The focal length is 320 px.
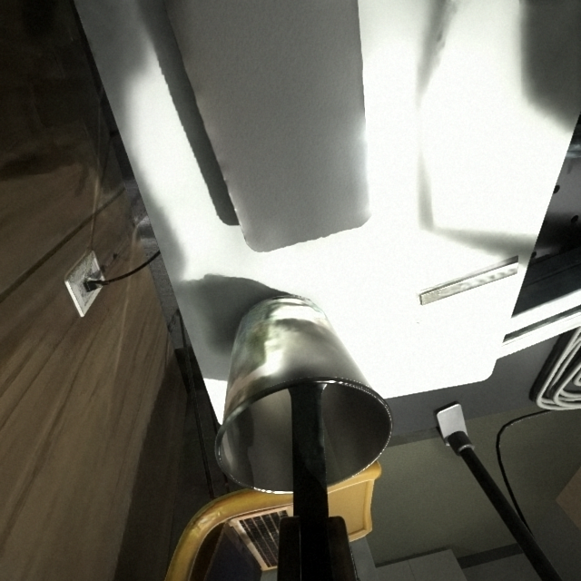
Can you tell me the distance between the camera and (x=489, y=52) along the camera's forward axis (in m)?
0.13

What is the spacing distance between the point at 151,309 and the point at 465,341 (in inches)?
42.34

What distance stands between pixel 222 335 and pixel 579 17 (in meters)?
0.21

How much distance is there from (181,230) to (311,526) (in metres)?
0.13

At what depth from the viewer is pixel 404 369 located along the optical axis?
21.8 centimetres

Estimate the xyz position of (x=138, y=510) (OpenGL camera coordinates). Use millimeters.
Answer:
(-381, -551, -797)

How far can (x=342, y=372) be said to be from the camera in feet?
0.39

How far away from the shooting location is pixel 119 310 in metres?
0.83

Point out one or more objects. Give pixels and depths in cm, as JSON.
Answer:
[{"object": "grey rectangular block", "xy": [303, 57], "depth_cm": 9.6}]

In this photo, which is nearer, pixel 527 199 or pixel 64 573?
pixel 527 199

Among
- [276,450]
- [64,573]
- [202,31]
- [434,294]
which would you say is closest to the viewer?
[202,31]

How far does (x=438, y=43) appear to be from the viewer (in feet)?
0.41

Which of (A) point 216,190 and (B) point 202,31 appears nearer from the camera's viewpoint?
(B) point 202,31

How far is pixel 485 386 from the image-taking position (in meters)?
0.35

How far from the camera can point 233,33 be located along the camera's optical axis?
0.09 metres

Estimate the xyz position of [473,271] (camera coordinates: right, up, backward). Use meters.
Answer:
(0.105, 0.011, -0.182)

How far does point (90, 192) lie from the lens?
752 millimetres
